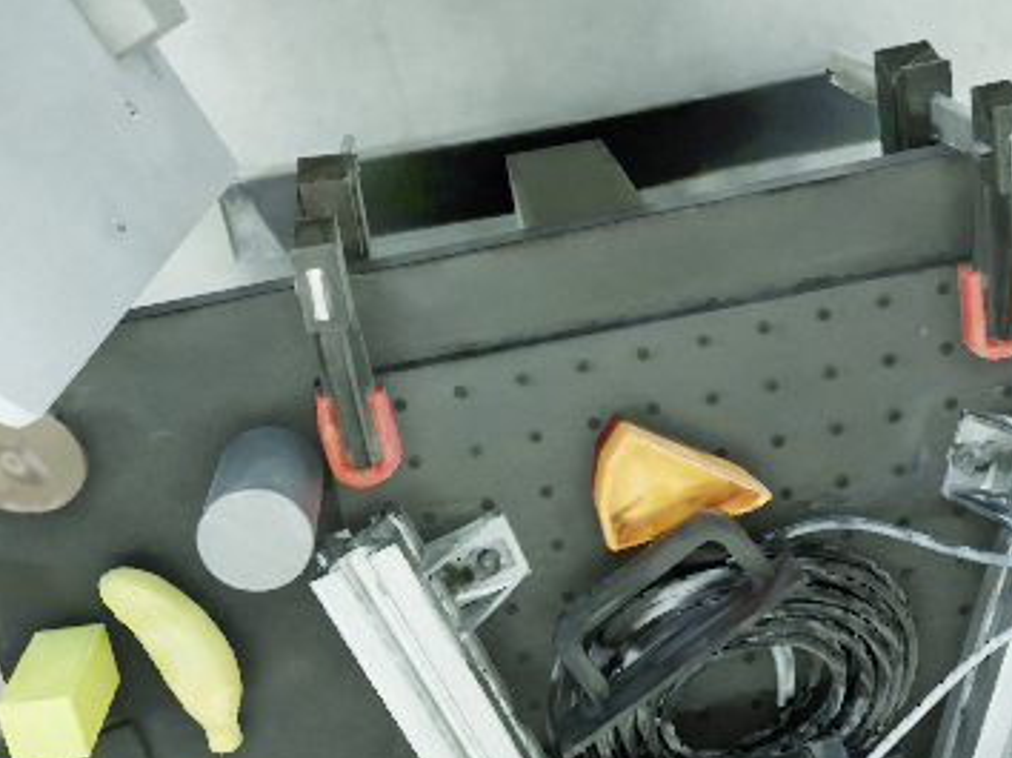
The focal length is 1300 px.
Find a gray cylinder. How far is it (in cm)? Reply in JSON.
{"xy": [253, 501], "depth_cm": 48.6}
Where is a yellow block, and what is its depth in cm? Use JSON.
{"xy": [32, 719], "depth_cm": 51.8}
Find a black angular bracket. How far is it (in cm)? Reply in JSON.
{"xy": [716, 630], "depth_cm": 52.7}
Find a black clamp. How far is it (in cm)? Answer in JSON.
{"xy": [996, 121], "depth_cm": 47.4}
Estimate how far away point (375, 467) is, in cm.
52.9
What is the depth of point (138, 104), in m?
0.68
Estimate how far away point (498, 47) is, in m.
1.16
